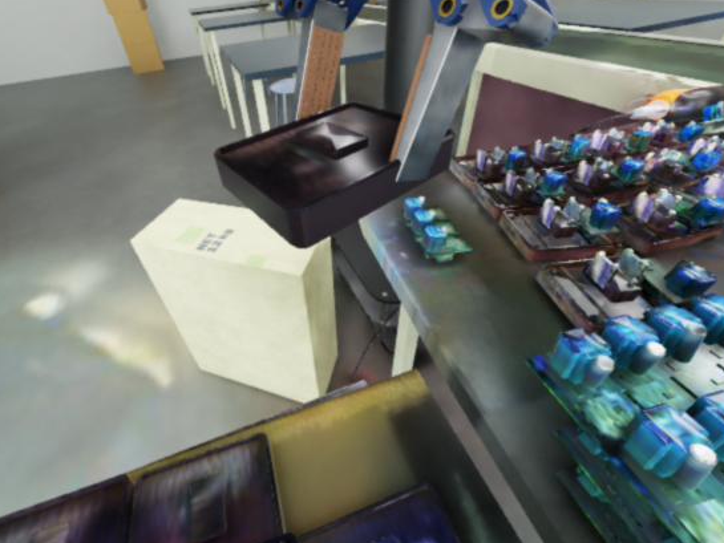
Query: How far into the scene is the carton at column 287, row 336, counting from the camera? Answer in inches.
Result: 31.6 inches
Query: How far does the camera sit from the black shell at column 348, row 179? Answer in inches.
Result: 5.1 inches
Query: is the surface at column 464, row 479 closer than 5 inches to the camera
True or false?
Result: False
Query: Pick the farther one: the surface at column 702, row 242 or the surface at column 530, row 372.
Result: The surface at column 702, row 242
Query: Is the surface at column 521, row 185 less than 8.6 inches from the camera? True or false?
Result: False
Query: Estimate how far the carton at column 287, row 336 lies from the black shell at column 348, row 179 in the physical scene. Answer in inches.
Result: 28.4 inches
